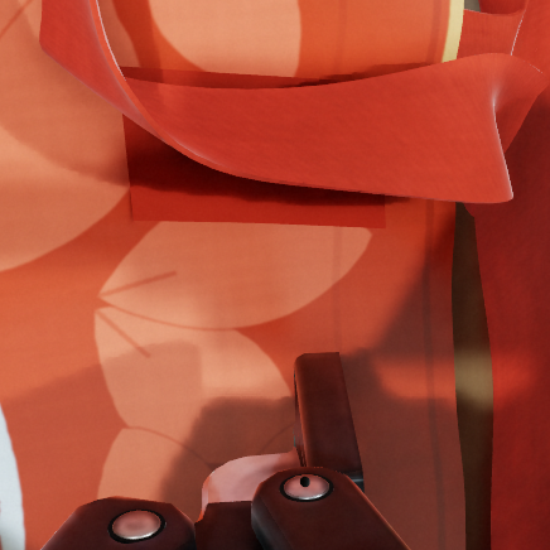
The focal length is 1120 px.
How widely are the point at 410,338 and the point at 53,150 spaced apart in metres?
0.068

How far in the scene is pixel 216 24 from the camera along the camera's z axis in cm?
16.8

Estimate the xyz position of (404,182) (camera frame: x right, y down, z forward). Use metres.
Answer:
(0.018, -0.013, 0.157)

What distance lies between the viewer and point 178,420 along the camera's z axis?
7.47 inches

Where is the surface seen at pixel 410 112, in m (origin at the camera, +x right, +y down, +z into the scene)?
(0.019, -0.023, 0.159)

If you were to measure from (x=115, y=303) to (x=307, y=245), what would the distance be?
0.032 metres

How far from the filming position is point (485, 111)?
0.166 m

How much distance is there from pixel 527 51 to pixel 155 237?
0.074 metres

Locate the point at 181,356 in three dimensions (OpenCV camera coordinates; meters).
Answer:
(-0.016, 0.013, 0.186)

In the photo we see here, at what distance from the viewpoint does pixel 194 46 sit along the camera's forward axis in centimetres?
16.8

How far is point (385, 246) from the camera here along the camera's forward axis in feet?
0.611

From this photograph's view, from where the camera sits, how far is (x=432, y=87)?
0.529 feet

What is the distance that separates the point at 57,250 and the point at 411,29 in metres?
0.065

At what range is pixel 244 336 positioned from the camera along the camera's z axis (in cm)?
18.7

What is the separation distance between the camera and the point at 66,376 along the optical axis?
0.596 feet

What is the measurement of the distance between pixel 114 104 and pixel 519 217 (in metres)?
0.086

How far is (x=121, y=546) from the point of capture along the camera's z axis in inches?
4.44

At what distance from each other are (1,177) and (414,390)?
7.9 cm
